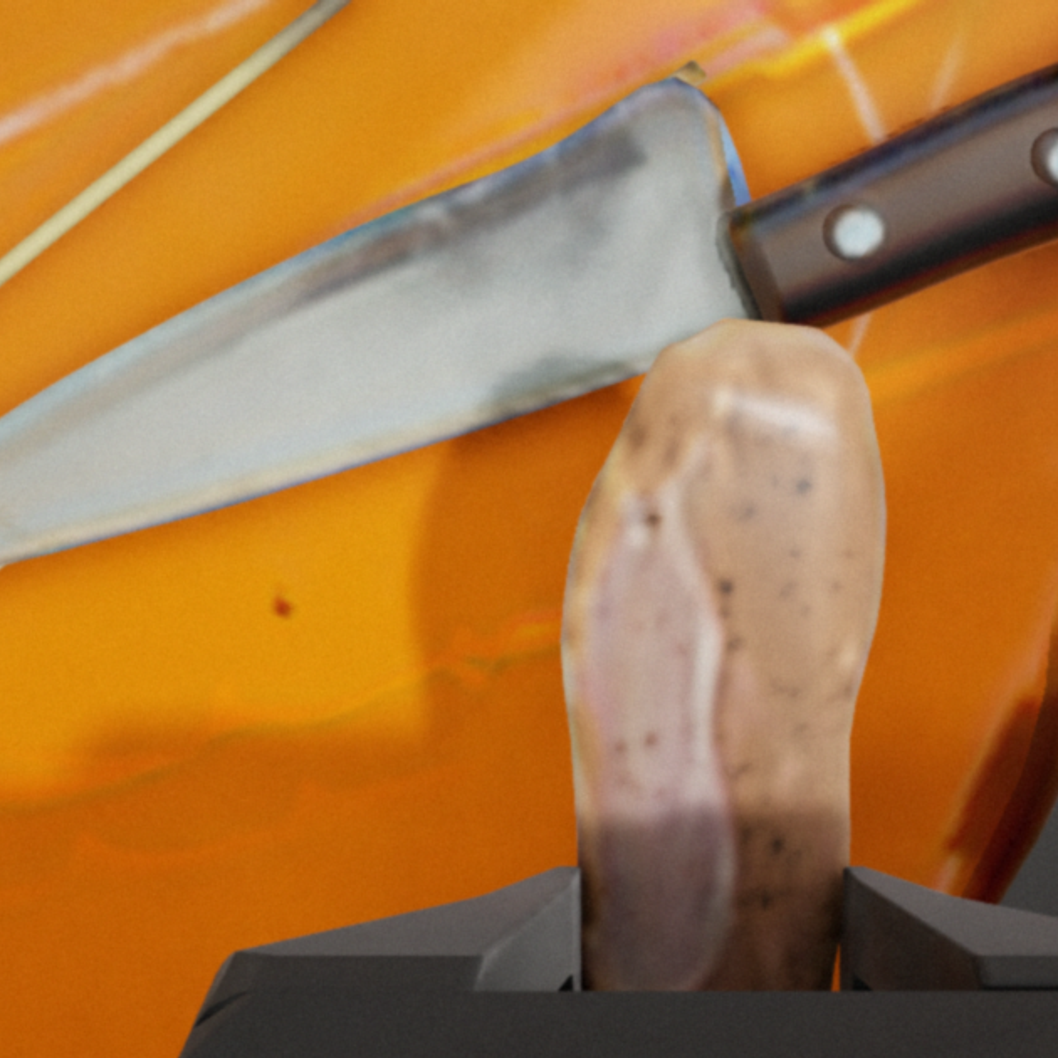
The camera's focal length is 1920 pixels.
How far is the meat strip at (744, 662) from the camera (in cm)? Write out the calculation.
True span ~ 3.2 cm
Endpoints: (561, 644), (862, 674)
Apparent span = sqrt((862 - 561)**2 + (674 - 644)**2) = 302 px
Distance = focal length * true span / apparent span = 1920 * 3.2 / 302 = 20.3 cm
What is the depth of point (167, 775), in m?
0.293
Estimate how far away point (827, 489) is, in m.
0.202
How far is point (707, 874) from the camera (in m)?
0.207
